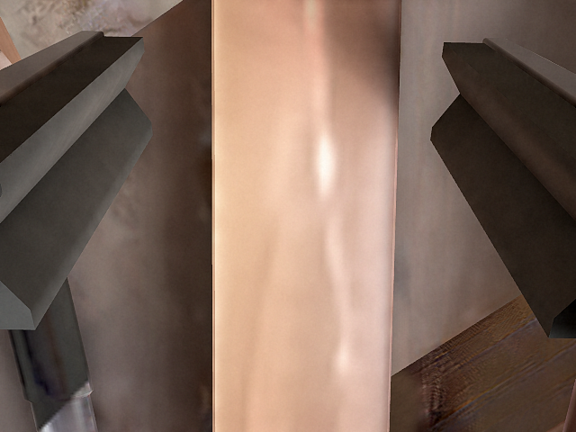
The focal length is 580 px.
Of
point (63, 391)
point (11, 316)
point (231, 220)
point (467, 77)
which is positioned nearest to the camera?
point (11, 316)

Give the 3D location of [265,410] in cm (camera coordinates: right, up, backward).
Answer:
(-0.5, -3.9, -11.8)

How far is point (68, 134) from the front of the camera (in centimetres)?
7.6

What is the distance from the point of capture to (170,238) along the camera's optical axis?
0.145m

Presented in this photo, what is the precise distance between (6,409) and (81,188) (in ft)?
0.314

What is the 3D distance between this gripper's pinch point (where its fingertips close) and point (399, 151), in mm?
38

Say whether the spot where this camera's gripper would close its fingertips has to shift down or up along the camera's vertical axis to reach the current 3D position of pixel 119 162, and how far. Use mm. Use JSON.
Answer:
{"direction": "down", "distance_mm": 18}

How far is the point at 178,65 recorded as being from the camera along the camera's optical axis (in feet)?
0.462

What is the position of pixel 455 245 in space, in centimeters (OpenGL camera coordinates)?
(4.2, -0.7, -14.5)

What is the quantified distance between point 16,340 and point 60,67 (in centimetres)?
7.7

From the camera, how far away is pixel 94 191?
85 millimetres

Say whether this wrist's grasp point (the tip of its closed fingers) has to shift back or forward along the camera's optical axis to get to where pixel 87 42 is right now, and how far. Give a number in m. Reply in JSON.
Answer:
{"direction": "back", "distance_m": 0.017}

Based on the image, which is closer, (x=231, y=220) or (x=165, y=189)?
(x=231, y=220)

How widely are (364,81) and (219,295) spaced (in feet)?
0.165

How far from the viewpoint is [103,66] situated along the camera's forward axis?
0.088 metres

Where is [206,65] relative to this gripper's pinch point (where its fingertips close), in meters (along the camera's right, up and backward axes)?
(-0.021, 0.010, -0.023)

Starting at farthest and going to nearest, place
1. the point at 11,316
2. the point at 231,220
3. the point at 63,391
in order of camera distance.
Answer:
the point at 63,391
the point at 231,220
the point at 11,316

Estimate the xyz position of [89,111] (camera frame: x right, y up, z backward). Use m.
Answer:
(-0.028, 0.015, -0.082)

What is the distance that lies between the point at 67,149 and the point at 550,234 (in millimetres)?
66

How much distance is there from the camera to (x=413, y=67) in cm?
14.1

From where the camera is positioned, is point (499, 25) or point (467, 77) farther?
point (499, 25)

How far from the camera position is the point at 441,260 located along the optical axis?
0.145 m

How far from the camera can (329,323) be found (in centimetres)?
11.6

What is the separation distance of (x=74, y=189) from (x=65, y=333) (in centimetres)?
6.9

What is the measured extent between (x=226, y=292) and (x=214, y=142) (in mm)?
29

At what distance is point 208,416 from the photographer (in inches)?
5.87

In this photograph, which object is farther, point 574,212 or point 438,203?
point 438,203
